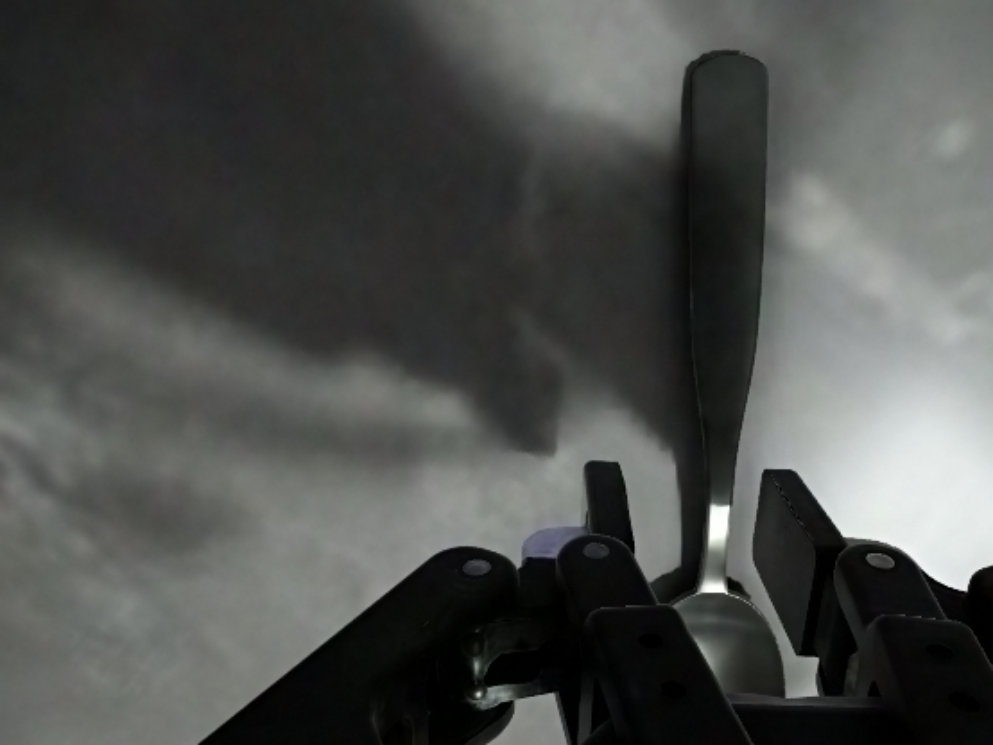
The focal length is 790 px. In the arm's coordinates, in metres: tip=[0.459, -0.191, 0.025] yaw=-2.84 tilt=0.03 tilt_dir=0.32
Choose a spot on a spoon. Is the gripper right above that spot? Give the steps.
Spoon: pixel (735, 188)
Where the gripper would land: (672, 465)
Offset right in the image: about 0.007 m
Offset up in the image: about 0.065 m
Image right, in the arm's axes = (cos(yaw), sin(yaw)) = (cos(-2.84), sin(-2.84)) = (-0.955, -0.297)
Image up, in the arm's axes = (-sin(yaw), cos(yaw)) = (0.297, -0.955)
Move = offset right * image right + offset up * image up = 0.007 * (-0.955, -0.297) + 0.065 * (0.297, -0.955) = (0.013, -0.064) m
Target = tip + move = (0.459, -0.191) + (0.013, -0.064) = (0.472, -0.255) m
Distance to move = sqrt(0.013^2 + (-0.064)^2) = 0.065 m
Lined up (within 0.02 m)? 0.065 >= 0.02, so no
